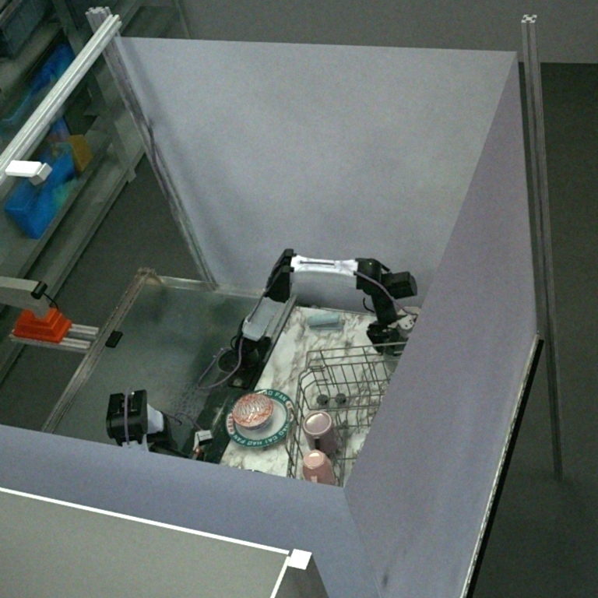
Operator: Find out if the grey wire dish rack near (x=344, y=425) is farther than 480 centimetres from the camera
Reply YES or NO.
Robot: NO
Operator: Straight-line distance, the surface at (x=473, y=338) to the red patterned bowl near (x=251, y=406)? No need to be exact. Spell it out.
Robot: ninety-one centimetres
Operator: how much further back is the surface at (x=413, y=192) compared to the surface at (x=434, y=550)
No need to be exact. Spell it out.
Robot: sixty-two centimetres
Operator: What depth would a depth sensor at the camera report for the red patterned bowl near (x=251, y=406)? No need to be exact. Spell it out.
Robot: three hundred twenty-two centimetres
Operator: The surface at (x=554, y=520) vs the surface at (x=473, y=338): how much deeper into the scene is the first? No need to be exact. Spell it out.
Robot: one hundred eighteen centimetres
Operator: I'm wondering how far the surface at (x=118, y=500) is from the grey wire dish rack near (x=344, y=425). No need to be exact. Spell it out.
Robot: ninety-nine centimetres
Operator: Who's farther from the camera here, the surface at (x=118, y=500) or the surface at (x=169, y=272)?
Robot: the surface at (x=169, y=272)
